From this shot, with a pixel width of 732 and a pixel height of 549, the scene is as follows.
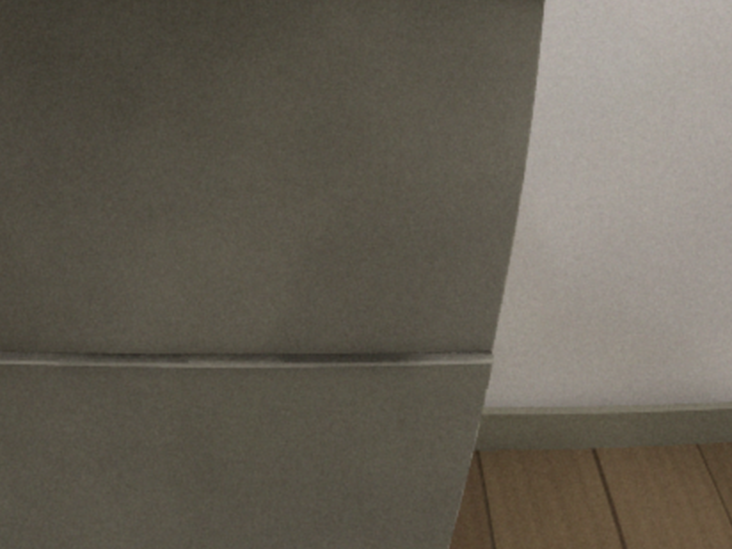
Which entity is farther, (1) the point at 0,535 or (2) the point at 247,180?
(1) the point at 0,535

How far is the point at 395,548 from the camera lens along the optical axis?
0.339 metres

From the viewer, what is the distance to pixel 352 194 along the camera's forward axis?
0.241m

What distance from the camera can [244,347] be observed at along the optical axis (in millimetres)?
271

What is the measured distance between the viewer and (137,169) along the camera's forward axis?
0.230 meters

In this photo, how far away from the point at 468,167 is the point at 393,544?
0.620 ft

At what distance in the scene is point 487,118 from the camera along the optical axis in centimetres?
23.0

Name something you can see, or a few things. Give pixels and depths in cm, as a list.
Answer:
- drawer [292, 487]: 30.9 cm

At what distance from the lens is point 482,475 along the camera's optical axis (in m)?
1.074

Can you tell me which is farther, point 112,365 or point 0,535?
point 0,535

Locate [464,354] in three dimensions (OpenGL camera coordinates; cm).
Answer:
(3.8, -3.0, -28.3)

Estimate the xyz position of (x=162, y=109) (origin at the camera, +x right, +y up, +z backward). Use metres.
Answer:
(-0.062, 0.051, -0.221)

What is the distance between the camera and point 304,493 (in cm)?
31.2

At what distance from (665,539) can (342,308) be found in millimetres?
913

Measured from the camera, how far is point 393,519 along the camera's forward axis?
327 millimetres

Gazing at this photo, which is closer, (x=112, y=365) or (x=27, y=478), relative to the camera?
(x=112, y=365)

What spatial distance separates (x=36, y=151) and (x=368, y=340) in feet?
0.442

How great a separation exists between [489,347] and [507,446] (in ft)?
2.894
